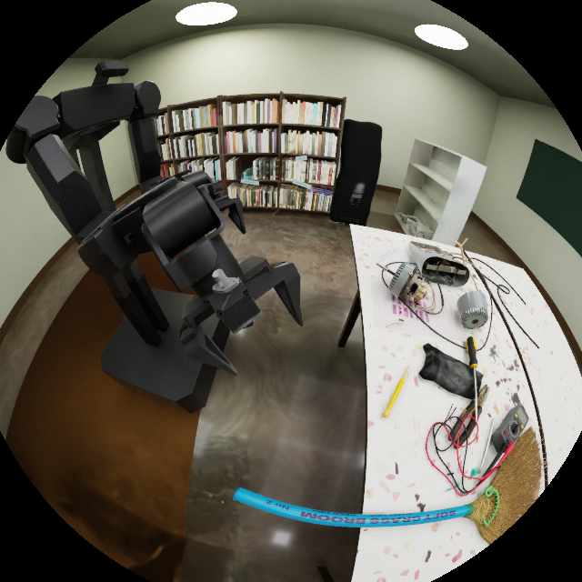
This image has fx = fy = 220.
What is the depth value of the tall black slab seen at 347,175? Round it.
The range from the camera to the tall black slab seen at 347,175 is 203 centimeters.

how far away is the broom seen at 265,505 from the camera in this shot
Round it.
From where the picture was taken, the broom seen at 265,505 is about 22 centimeters away.

In this photo, does the grey fan motor seen at 408,275 lie less than 30 centimeters from the point the shot was taken from?
no

The spot at pixel 306,447 or the spot at pixel 185,217: which one is nearer the camera?
Of the spot at pixel 306,447 and the spot at pixel 185,217, the lower depth value goes to the spot at pixel 185,217.

Please compare the white shelf seen at 455,188 and the spot at pixel 276,492 and say which is nearer to the camera.
Weighing the white shelf seen at 455,188 against the spot at pixel 276,492 for camera distance, the nearer is the spot at pixel 276,492.

Tell me the distance between the broom seen at 265,505 and the grey fan motor seen at 408,275. Round it.
The broom seen at 265,505 and the grey fan motor seen at 408,275 are 57 centimeters apart.

What depth does the camera see the spot at pixel 372,412 at? Round it.
From the viewpoint of this photo, the spot at pixel 372,412 is 36 centimeters away.

How much farther from the viewer is the spot at pixel 318,138 than the spot at pixel 156,412? Round it.
The range offset of the spot at pixel 318,138 beyond the spot at pixel 156,412 is 89 centimeters.

